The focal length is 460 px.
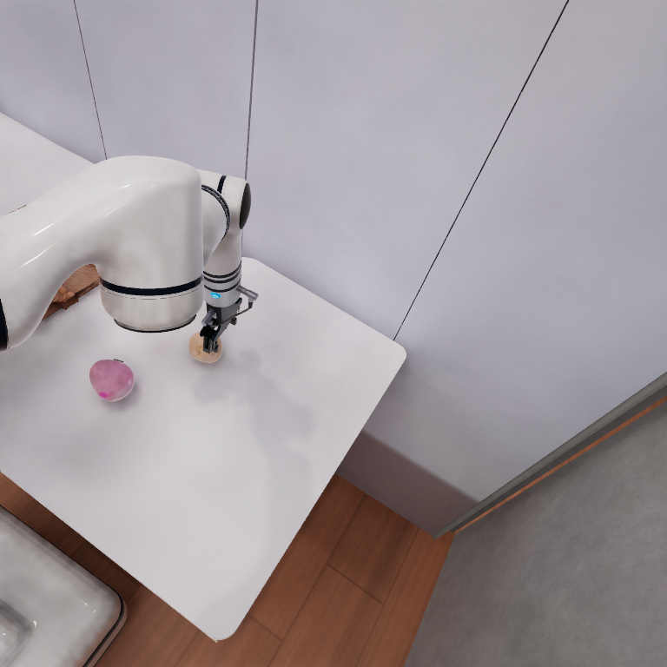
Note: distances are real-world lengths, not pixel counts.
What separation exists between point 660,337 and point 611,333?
6.2 cm

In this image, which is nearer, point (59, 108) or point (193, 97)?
point (193, 97)

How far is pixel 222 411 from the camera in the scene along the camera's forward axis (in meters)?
0.79

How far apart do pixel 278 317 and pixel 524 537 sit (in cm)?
72.2

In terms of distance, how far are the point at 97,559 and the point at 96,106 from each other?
1.15m

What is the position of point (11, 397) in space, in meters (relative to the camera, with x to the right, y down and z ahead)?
(-0.518, 0.103, 0.737)

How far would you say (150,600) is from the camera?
4.021ft

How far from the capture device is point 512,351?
83.6 centimetres

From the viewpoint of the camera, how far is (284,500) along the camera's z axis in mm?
724

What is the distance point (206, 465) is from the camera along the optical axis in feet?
2.40

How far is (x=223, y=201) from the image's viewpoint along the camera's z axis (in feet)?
1.39

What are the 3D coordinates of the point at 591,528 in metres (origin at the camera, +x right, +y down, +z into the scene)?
(0.442, 0.335, 0.786)

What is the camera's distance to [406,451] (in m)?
1.23

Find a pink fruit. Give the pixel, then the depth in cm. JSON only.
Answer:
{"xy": [105, 375], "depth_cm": 72.3}

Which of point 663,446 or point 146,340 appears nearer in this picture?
point 663,446

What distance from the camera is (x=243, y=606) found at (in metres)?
0.63

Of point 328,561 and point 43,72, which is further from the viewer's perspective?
point 328,561

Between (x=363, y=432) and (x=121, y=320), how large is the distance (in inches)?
40.91
